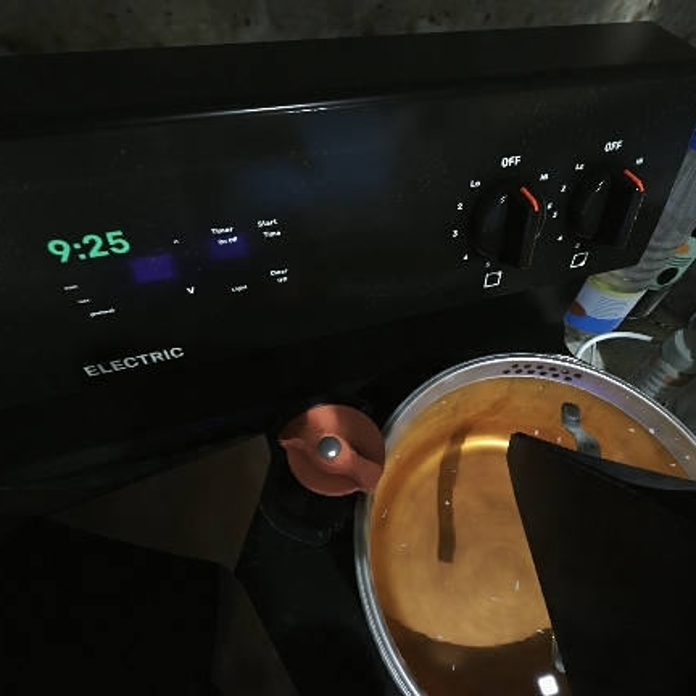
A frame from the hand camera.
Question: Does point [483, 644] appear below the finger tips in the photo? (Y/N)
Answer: Y

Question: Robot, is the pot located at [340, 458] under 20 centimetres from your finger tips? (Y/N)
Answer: Y

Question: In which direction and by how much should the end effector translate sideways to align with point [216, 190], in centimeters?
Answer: left by 8.7 centimetres

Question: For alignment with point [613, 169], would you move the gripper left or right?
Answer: right

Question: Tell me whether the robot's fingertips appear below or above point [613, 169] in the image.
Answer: below

